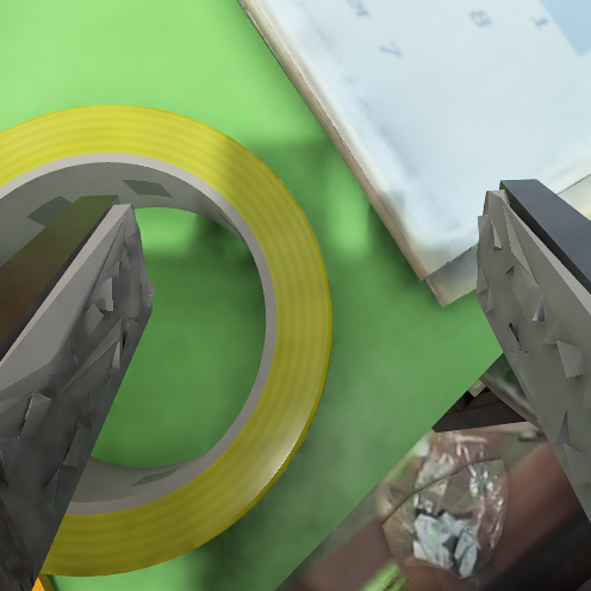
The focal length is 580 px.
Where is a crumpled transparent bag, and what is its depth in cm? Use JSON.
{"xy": [466, 537], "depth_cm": 82.6}
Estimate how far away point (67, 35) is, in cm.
19.5
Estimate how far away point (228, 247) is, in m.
0.18
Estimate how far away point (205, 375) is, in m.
0.17
